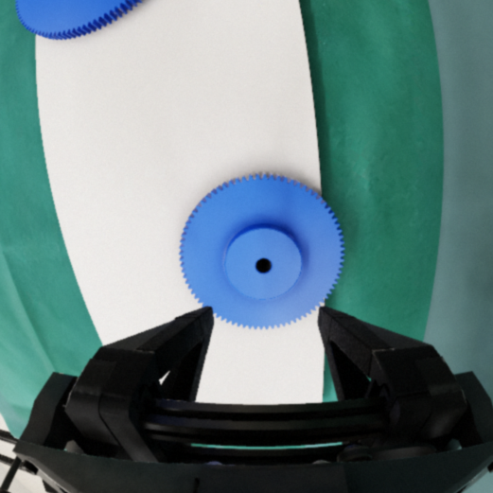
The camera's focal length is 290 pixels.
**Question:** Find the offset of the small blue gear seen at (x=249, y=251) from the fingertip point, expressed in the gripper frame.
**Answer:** Go 0.9 cm to the left, 1.7 cm up and 4.9 cm forward.

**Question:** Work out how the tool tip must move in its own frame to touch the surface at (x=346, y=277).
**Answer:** In the end effector's own frame, reaching the surface at (x=346, y=277) takes a move of 7.6 cm to the right, 2.7 cm down and 9.2 cm forward.

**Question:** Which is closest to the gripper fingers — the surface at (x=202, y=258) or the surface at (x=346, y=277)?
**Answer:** The surface at (x=202, y=258) is the nearer one.

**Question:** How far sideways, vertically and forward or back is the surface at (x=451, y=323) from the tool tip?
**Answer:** Travel 19.0 cm to the right, 6.5 cm down and 6.4 cm forward.

